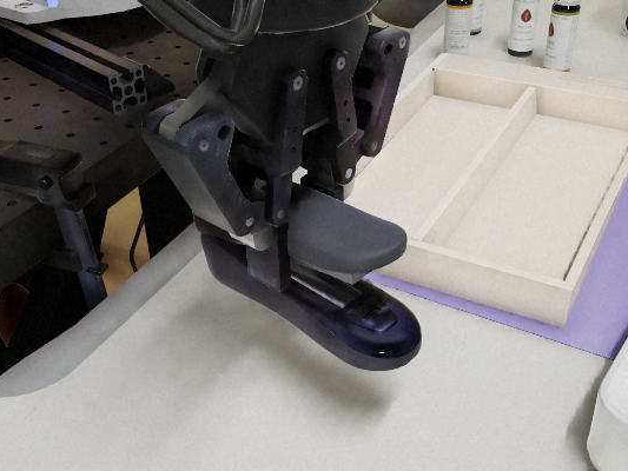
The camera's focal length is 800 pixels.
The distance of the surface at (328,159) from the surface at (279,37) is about 74 mm.
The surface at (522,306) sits 451 mm from the camera.
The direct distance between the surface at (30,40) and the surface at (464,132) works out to 362 mm.
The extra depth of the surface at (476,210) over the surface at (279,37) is 241 mm.
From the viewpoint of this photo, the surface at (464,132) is 634 mm away.
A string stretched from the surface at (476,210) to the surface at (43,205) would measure 283 mm.
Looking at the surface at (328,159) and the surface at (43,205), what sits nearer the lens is the surface at (328,159).
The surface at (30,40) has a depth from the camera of 655 mm.
